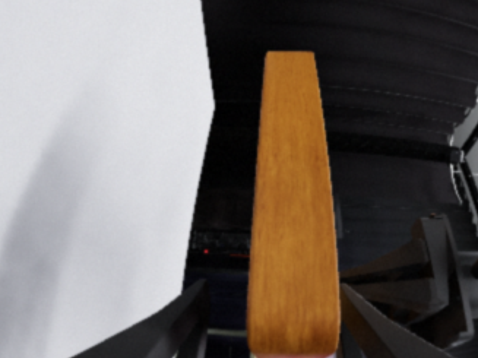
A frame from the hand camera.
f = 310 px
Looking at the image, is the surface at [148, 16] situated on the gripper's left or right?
Left.
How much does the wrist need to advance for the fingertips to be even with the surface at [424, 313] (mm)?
49 millimetres.
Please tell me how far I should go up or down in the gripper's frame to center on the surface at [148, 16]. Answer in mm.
Up by 152 millimetres.
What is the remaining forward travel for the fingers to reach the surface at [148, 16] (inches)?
10 inches.
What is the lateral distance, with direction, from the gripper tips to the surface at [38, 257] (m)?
Left by 0.15 metres.
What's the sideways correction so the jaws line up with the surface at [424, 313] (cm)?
Right by 11 centimetres.
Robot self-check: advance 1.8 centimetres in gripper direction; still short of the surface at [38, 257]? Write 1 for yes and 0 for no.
1
